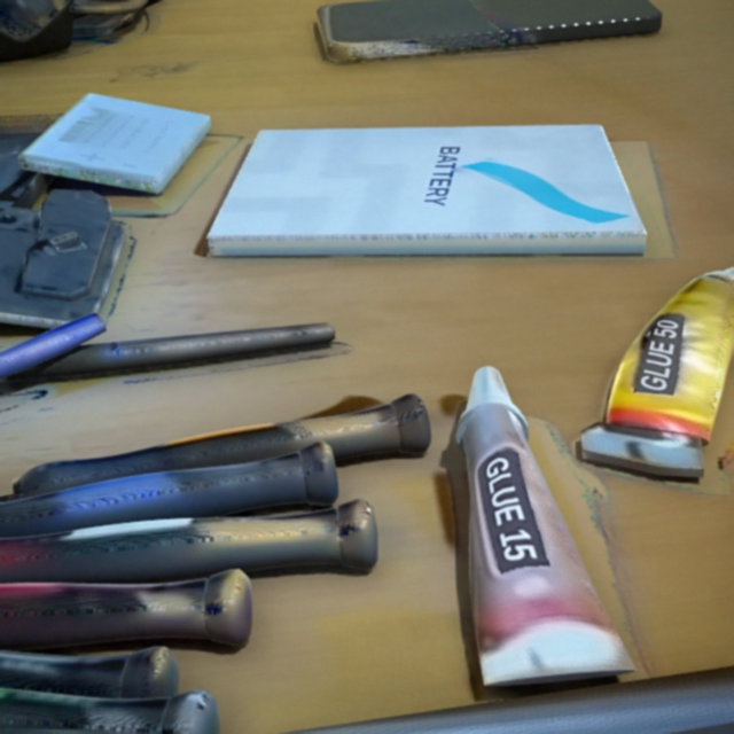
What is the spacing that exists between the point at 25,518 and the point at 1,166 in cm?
25.1

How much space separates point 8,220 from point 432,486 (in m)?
0.199

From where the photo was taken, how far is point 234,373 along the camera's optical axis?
362mm

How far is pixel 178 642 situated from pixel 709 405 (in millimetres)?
142

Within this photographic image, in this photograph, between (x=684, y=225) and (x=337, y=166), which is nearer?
(x=684, y=225)

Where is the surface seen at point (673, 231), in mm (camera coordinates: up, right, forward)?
(44, 99, 424)

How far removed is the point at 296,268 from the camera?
0.417 meters

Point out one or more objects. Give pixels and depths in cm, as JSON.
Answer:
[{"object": "small screwdriver", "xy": [28, 614], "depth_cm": 26.2}, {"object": "dark flat phone component", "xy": [80, 232], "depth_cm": 43.0}, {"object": "yellow glue tube", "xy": [657, 395], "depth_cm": 32.7}, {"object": "white flat box", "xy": [430, 215], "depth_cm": 42.8}]

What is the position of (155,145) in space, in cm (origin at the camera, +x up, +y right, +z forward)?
(8.5, -8.1, 50.0)

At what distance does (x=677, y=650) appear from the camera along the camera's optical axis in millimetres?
257

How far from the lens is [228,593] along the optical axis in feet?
0.852

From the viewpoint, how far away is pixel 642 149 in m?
0.487

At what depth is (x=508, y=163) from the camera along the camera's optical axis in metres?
0.463

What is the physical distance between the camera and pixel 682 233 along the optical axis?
42.2 centimetres

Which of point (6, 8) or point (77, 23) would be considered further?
point (77, 23)

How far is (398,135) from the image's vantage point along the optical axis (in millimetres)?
494

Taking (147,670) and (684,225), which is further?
(684,225)

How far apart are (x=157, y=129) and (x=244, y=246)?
0.114 metres
